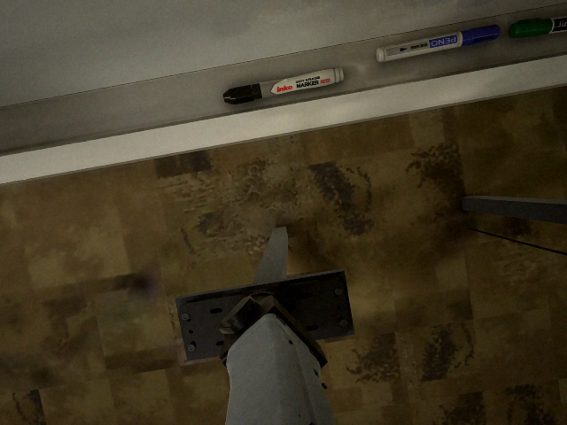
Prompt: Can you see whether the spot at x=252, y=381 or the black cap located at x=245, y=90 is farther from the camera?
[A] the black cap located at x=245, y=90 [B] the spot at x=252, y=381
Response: A

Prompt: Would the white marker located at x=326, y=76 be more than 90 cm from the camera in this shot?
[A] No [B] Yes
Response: A

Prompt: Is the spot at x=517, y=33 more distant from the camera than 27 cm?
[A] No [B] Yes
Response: B

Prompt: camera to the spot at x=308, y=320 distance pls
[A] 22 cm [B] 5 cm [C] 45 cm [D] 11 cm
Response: C

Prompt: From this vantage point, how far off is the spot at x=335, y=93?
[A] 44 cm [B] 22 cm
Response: A

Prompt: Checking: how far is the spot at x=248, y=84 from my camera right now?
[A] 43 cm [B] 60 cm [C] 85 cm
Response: A

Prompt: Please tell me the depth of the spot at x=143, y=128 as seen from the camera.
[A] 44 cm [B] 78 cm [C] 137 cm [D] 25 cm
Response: A

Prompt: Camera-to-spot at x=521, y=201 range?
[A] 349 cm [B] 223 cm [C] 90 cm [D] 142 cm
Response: C

